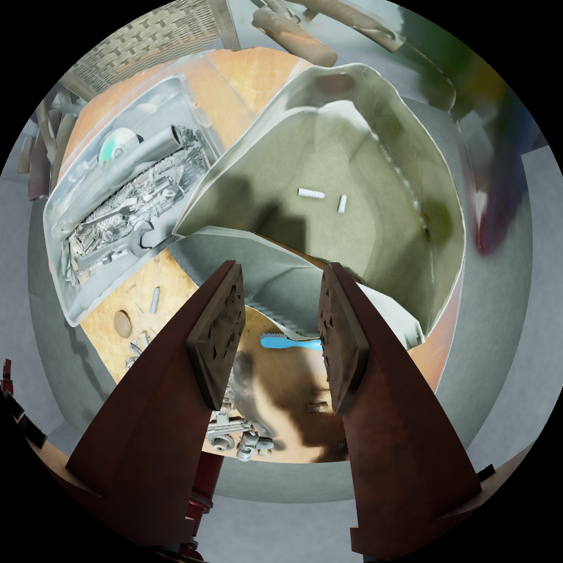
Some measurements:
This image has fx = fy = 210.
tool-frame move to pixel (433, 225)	Right by 0.155 meters; up by 0.015 meters; forward by 0.122 meters
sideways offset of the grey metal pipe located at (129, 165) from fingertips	Left by 0.216 meters
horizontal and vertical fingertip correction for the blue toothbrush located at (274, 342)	Left by 0.013 meters; down by 0.144 meters
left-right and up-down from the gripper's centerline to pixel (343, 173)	Right by 0.077 meters; up by 0.063 meters
